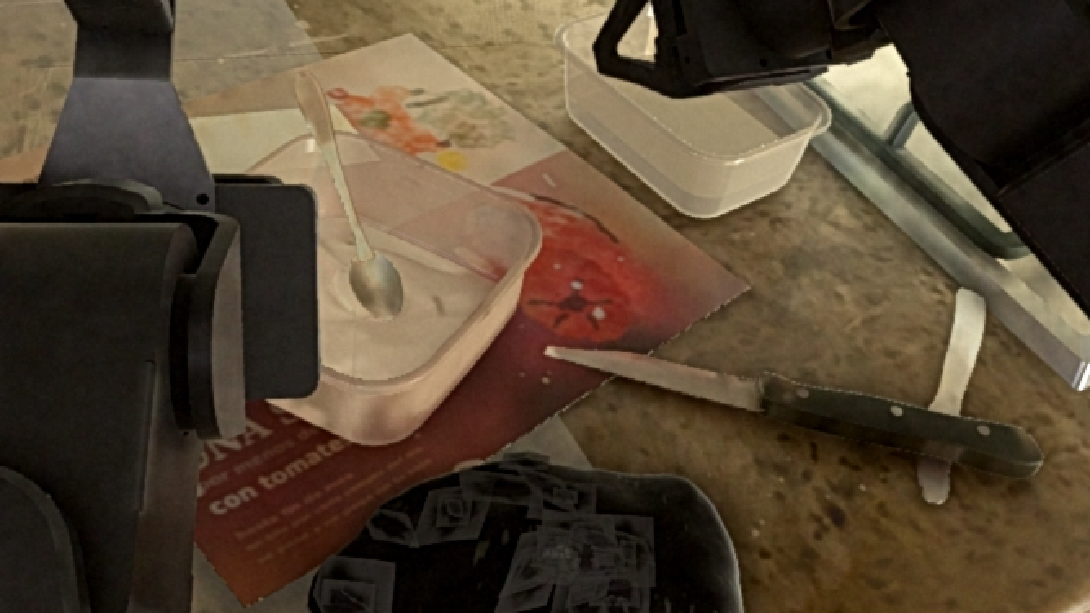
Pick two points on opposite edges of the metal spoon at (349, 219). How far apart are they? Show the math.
True size ≈ 12.2 cm
Opposite edges: (293, 84), (391, 319)
Size in the image = √((391 - 293)² + (319 - 84)²) = 255 px
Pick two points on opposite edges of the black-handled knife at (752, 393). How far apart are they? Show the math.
True size ≈ 23.0 cm
Opposite edges: (546, 348), (1042, 458)
Size in the image = √((1042 - 546)² + (458 - 348)²) = 508 px
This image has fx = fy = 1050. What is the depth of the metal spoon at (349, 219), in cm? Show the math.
Depth = focal length · true size / size in the image = 1050 · 12.2 / 255 = 50.2 cm
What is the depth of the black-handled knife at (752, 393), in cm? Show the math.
Depth = focal length · true size / size in the image = 1050 · 23.0 / 508 = 47.5 cm
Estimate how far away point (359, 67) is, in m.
0.64
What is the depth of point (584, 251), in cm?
54.5
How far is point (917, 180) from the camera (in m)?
0.61
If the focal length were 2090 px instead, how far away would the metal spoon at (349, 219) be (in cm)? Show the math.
Depth = focal length · true size / size in the image = 2090 · 12.2 / 255 = 100.0 cm
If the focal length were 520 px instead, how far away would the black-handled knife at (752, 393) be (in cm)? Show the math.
Depth = focal length · true size / size in the image = 520 · 23.0 / 508 = 23.5 cm
